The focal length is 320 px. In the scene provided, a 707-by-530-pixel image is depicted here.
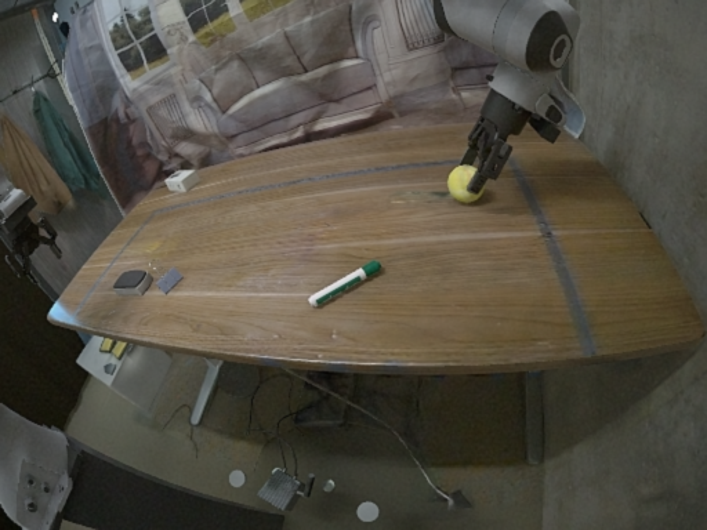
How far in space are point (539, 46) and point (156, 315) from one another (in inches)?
28.16

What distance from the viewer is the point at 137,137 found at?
1.003 m

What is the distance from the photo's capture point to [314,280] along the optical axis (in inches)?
19.19

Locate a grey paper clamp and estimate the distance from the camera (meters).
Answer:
[166, 280], 0.559 meters

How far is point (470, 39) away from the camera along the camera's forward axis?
0.321 metres

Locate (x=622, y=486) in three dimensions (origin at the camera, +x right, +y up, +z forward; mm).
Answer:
(517, -427, 352)

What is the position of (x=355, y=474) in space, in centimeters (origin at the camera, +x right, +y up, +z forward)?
(0.7, -75.6, 98.7)

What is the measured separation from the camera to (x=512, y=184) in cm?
55.5

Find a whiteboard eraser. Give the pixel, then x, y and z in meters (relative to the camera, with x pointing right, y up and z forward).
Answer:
(136,287), at (-0.456, -0.048, 0.563)

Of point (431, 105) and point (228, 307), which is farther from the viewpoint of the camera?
point (431, 105)

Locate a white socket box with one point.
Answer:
[185, 175]

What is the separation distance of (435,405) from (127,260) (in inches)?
45.14

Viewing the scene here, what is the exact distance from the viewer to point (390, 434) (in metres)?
1.076

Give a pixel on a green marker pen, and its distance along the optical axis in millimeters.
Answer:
(362,272), 453 millimeters

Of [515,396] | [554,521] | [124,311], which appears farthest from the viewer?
[515,396]

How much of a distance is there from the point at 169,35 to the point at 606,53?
1.183 metres

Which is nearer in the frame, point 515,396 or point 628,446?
point 628,446

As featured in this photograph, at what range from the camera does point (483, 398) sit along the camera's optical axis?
1.083 meters

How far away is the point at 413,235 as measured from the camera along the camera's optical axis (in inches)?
20.13

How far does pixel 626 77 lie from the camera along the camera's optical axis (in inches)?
14.56

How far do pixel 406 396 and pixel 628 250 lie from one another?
99.3 cm
